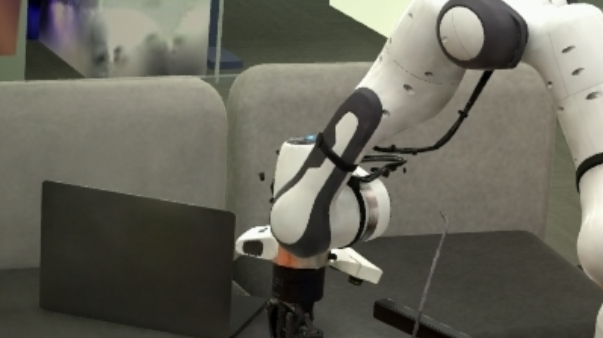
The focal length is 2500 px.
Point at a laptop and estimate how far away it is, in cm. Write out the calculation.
Location: (80, 239)
Edges: (41, 245), (232, 277)
Size in pixels = √((232 - 41)² + (277 - 245)²) = 194 px
Real size ≈ 35.9 cm
Depth = focal length · real size / size in pixels = 2500 · 35.9 / 194 = 462.6 cm
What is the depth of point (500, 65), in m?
3.09
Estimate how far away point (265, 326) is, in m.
4.52
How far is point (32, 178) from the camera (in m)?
4.67
